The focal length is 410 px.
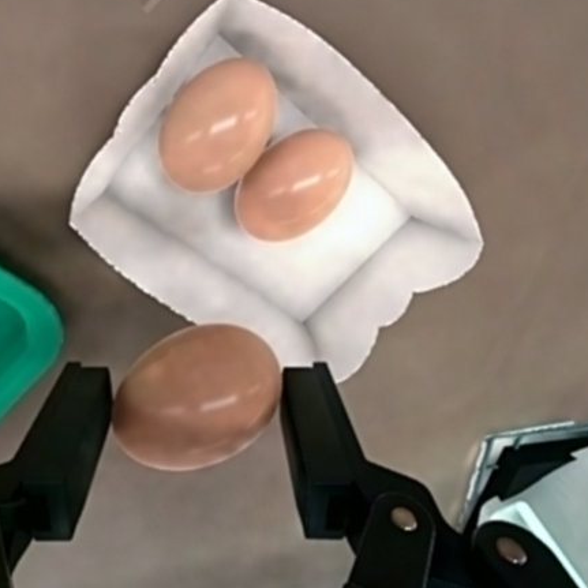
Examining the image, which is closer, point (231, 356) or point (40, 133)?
point (231, 356)

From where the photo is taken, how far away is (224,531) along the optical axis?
372 millimetres

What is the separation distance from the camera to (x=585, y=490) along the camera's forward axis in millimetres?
392

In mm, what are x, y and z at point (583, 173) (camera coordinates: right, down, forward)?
(156, -72, 263)

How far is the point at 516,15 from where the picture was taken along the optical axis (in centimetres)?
19.8

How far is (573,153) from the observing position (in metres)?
0.252

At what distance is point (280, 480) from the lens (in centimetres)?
35.2

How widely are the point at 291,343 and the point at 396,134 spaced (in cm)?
12.1

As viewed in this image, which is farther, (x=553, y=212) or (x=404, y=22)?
(x=553, y=212)

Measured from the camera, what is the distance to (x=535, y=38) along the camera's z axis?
0.207 m

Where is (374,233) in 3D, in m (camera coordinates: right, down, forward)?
(0.041, -0.037, 0.242)

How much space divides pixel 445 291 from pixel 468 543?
0.200m

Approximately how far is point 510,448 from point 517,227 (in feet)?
0.689

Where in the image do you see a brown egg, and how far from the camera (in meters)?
(160, 416), 0.118 meters

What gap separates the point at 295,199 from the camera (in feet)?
0.552

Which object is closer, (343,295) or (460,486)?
(343,295)

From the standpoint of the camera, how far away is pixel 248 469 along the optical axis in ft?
1.096

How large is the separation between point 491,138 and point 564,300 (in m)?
0.141
